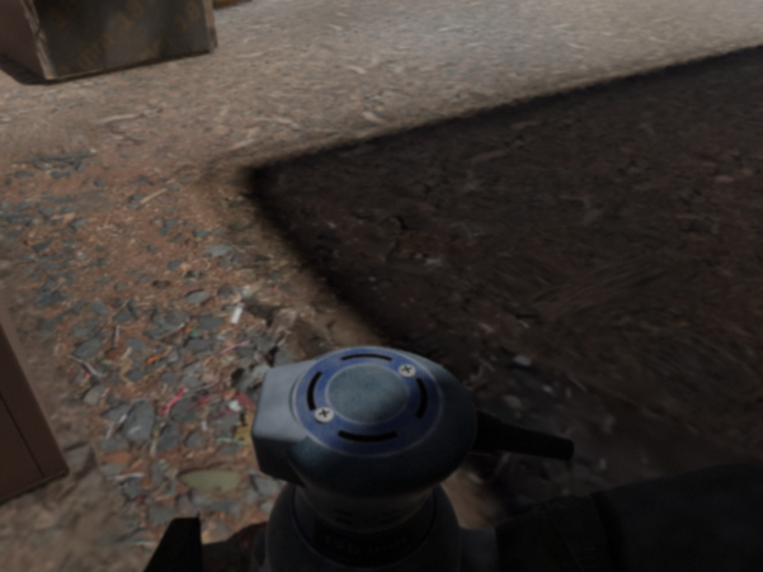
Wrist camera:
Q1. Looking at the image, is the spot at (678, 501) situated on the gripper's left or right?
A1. right

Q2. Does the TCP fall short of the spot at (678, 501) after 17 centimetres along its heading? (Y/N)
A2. N

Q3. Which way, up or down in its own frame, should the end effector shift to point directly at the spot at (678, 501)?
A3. down

